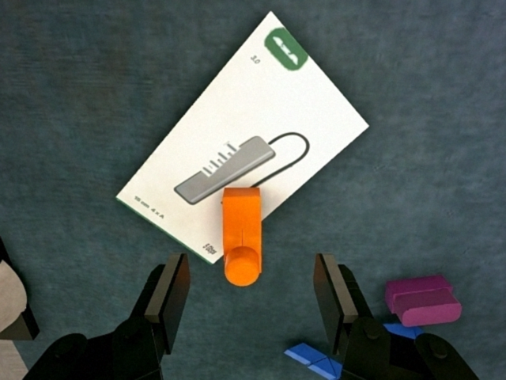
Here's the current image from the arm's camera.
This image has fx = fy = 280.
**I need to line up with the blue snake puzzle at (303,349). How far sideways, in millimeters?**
right 64 mm

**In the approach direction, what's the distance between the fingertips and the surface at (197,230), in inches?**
~4.4 in

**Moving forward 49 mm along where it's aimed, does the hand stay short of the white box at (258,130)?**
yep

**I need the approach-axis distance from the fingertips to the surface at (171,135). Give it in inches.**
~4.4 in

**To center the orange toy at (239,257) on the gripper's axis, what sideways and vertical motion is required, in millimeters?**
left 9 mm, then down 44 mm

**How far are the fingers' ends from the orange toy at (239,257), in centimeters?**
~7.6 cm

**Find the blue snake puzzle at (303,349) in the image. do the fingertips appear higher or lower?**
higher

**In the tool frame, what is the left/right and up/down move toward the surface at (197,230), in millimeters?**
left 52 mm, then down 54 mm

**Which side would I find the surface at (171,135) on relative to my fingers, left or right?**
left

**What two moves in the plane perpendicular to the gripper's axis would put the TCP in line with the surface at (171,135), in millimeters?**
left 64 mm, then up 37 mm

